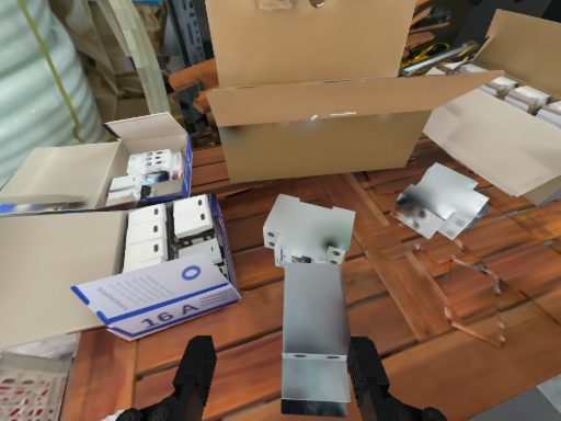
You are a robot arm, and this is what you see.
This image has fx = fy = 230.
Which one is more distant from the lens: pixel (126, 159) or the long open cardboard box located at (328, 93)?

pixel (126, 159)

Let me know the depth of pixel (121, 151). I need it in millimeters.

~351 millimeters

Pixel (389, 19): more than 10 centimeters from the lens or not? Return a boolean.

true

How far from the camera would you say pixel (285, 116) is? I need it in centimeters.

~26.8 centimeters

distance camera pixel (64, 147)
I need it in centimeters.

~33.2 centimeters

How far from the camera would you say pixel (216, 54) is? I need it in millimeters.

~310 millimeters

